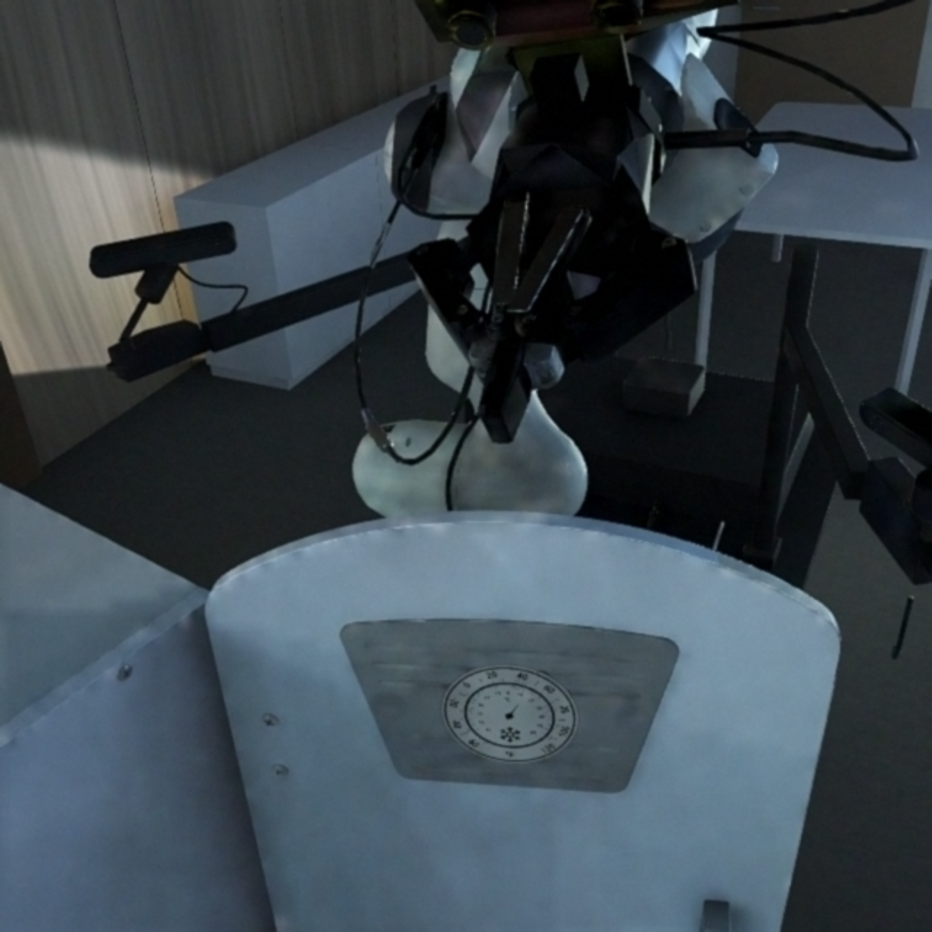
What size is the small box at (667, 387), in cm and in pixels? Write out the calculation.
Real size ≈ 14.2 cm
Opposite edges: (625, 380), (701, 393)
Size in pixels = √((701 − 625)² + (393 − 380)²) = 77 px
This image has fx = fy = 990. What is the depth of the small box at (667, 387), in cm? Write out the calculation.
Distance = focal length × real size ÷ size in pixels = 990 × 14.2 ÷ 77 = 182.6 cm
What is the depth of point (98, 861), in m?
0.402
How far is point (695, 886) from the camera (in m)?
0.457
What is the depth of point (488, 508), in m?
1.029
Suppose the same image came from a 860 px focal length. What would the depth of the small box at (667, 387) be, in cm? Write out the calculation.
Distance = focal length × real size ÷ size in pixels = 860 × 14.2 ÷ 77 = 158.6 cm
